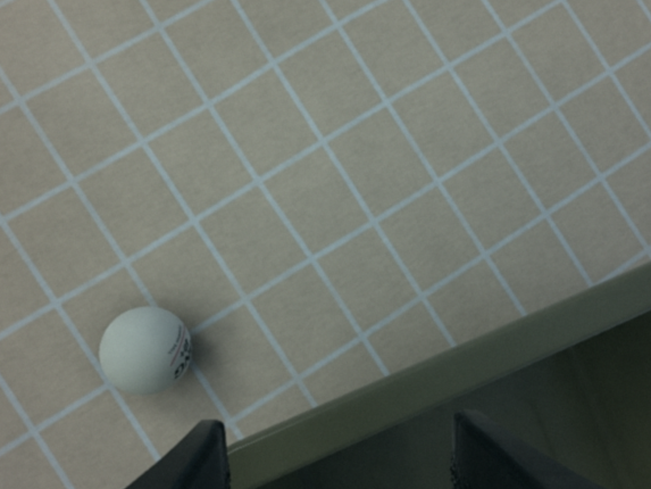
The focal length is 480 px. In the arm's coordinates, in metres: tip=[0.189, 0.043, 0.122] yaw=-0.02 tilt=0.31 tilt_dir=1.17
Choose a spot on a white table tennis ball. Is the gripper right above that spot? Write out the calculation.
White table tennis ball: at (149, 362)
Where the gripper would land: (321, 412)
Offset right in the picture ~ -0.066 m
Offset up in the picture ~ 0.013 m
Picture right, in the arm's axes = (cos(yaw), sin(yaw)) = (cos(-0.02), sin(-0.02)) = (1.000, -0.020)
Picture up, in the arm's axes = (-sin(yaw), cos(yaw)) = (0.020, 1.000)
Move = offset right * picture right + offset up * picture up = -0.066 * (1.000, -0.020) + 0.013 * (0.020, 1.000) = (-0.066, 0.014) m
Goal = tip + move = (0.189, 0.043) + (-0.066, 0.014) = (0.123, 0.057) m
Distance to move = sqrt((-0.066)**2 + 0.014**2) = 0.067 m
Lined up (within 0.02 m)? 0.067 >= 0.02, so no
